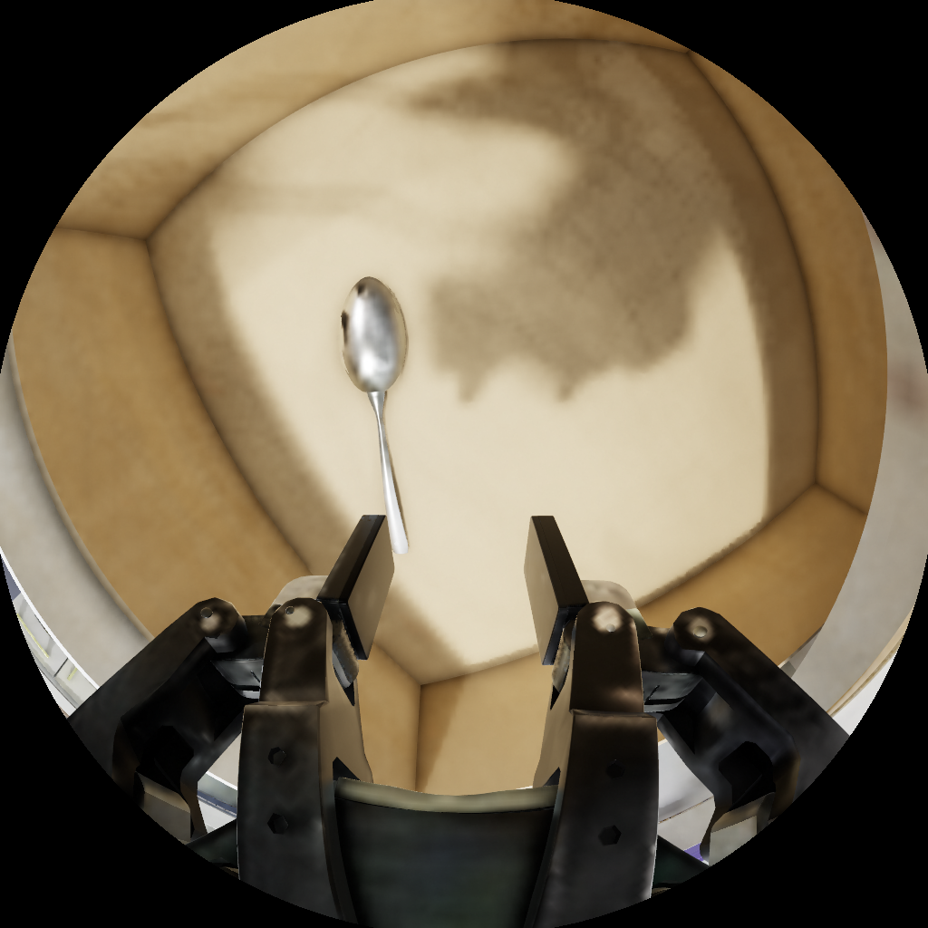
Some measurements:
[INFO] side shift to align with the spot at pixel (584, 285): right: 6.5 cm
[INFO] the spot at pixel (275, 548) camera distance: 17.9 cm
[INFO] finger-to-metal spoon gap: 11.2 cm
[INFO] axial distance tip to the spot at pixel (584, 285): 8.8 cm
